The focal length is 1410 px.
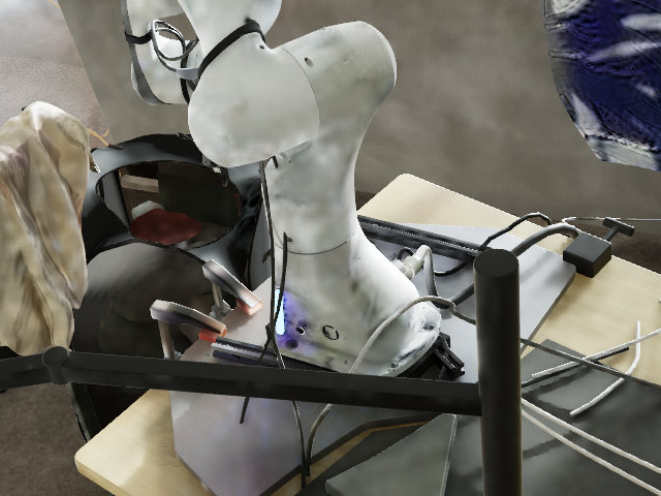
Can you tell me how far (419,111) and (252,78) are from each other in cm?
131.0

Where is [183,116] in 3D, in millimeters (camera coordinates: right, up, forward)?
(-321, 287, 3083)

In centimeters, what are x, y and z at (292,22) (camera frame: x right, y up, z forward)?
(-7.3, 43.8, 274.1)

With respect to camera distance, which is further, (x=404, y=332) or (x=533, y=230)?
(x=533, y=230)

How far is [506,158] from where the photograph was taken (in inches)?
112.12

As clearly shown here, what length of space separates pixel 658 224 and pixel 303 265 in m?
1.353

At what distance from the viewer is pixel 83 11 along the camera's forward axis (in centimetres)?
291.9

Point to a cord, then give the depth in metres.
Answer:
(571,357), 1.706 metres

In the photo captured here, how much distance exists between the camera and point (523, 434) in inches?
65.97

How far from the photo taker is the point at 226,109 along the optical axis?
1527 millimetres

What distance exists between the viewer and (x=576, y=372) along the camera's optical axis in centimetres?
174.5

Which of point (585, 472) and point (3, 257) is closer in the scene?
point (585, 472)

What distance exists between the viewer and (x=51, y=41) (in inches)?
155.29

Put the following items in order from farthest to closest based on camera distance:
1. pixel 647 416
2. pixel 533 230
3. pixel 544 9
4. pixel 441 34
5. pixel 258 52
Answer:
1. pixel 441 34
2. pixel 544 9
3. pixel 533 230
4. pixel 647 416
5. pixel 258 52

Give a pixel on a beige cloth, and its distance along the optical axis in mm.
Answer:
(12, 188), 1974 mm

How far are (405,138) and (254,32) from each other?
1350 mm

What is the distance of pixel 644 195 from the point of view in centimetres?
280.1

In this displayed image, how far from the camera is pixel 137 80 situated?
211.9 centimetres

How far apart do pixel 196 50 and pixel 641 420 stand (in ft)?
2.858
